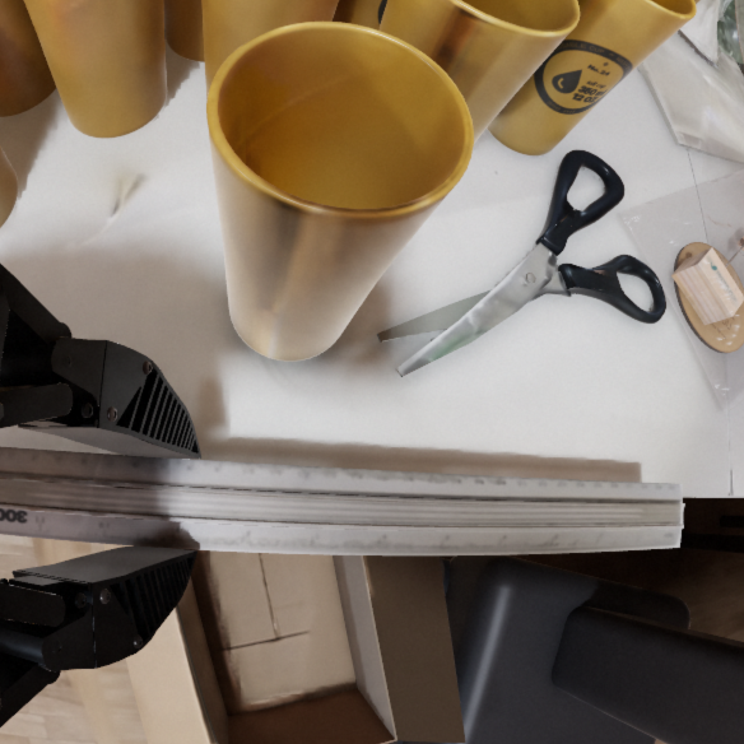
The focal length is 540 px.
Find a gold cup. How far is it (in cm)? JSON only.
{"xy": [342, 106], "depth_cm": 14.5}
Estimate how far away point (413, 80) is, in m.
0.127
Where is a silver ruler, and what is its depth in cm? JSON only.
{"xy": [70, 491], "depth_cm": 16.8}
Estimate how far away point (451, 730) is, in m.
0.685
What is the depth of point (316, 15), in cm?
16.8
